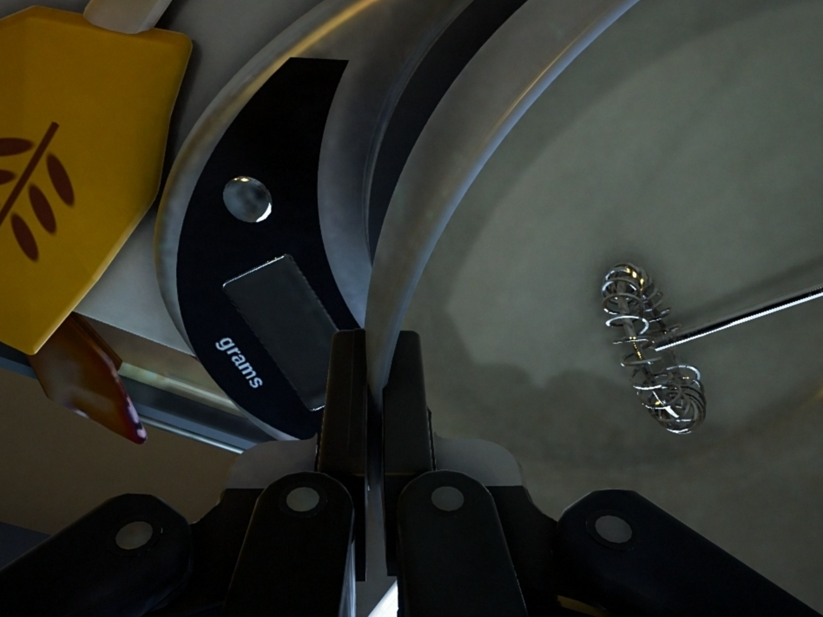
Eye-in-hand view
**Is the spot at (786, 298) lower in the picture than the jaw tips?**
No.

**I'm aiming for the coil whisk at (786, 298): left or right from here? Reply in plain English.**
Relative to the end effector, the coil whisk at (786, 298) falls on the right.

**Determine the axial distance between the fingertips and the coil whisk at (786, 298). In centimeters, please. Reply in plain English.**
Along the gripper's pointing direction, the coil whisk at (786, 298) lies ahead of the fingertips by 2.3 centimeters.

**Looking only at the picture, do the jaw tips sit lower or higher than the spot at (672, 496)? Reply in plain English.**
In the picture, the jaw tips appear higher than the spot at (672, 496).

